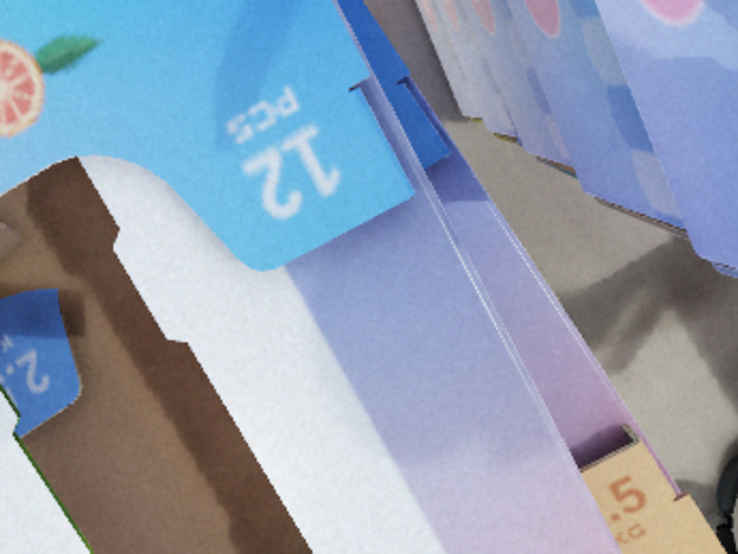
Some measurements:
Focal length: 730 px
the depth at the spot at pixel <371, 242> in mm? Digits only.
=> 222
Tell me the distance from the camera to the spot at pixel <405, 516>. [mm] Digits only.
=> 244
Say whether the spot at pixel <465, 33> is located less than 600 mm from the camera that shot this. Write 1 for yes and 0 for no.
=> 1
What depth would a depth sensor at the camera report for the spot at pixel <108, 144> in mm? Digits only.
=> 206
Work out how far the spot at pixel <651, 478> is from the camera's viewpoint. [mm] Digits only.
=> 333
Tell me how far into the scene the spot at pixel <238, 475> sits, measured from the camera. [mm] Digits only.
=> 335
